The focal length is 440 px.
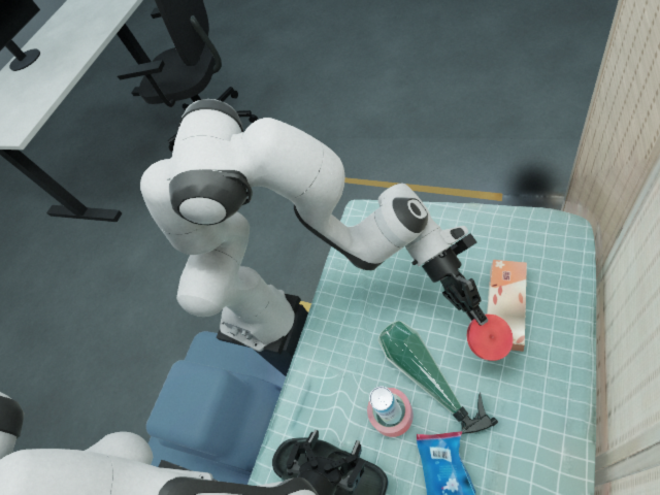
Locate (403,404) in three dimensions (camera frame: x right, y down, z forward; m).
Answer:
(0.176, 0.377, 1.047)

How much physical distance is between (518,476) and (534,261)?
52.5cm

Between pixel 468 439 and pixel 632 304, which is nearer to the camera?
pixel 632 304

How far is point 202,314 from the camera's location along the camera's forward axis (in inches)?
36.08

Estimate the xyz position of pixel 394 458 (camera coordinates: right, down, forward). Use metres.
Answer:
(0.145, 0.478, 0.991)

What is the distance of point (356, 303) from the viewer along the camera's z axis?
4.017 ft

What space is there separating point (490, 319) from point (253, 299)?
543mm

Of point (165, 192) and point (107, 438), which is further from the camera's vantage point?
point (107, 438)

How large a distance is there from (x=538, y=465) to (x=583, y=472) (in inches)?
3.25

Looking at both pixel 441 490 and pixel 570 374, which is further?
pixel 570 374

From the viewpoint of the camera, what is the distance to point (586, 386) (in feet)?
3.164

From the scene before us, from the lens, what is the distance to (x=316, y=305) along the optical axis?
49.41 inches

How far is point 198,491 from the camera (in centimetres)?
53.6

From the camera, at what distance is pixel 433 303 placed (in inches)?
45.80

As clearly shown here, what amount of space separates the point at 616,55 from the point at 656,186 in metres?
0.478

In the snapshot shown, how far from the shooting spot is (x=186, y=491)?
1.730 feet

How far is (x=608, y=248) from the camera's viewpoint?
106.3 centimetres
